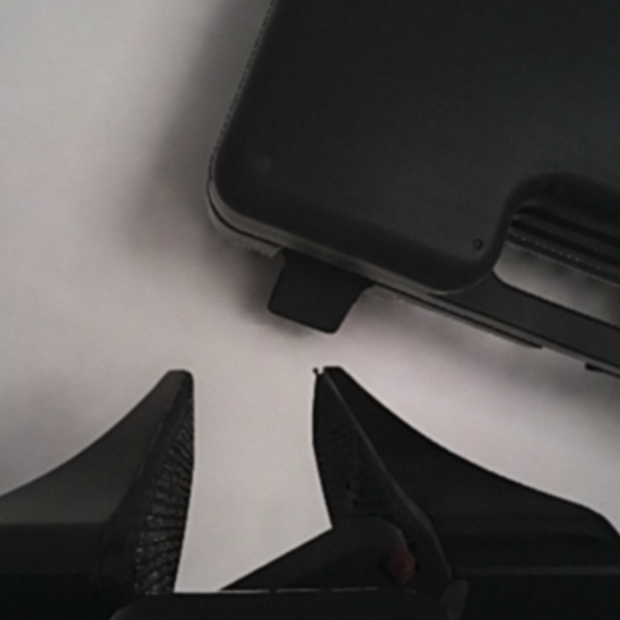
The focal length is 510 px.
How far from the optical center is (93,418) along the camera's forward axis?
169 mm

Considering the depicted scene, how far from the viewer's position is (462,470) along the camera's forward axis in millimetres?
76

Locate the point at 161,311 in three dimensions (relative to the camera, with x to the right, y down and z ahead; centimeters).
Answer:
(-5.4, 0.0, 17.8)

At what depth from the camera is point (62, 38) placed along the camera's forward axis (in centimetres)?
17.6

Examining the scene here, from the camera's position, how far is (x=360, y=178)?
13.7cm

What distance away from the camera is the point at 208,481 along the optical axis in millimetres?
177

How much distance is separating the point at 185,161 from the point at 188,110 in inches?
0.78

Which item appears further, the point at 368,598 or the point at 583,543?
the point at 583,543

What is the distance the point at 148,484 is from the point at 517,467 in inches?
6.74

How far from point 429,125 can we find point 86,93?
12.4cm

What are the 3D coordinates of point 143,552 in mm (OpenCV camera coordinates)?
(-21, 29, 61)

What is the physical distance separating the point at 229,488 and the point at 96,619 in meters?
0.132

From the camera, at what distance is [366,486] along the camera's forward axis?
8.3 centimetres

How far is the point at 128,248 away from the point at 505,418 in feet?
0.507

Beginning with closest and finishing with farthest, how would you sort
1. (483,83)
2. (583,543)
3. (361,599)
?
(361,599) → (583,543) → (483,83)

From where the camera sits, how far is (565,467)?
21.0cm

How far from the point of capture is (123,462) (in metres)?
0.074

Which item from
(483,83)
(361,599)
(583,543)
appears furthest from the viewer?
(483,83)

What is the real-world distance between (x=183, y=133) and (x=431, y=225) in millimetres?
101

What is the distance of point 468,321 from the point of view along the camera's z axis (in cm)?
17.7

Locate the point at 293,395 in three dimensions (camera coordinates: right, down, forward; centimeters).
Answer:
(-0.7, 3.1, 18.7)
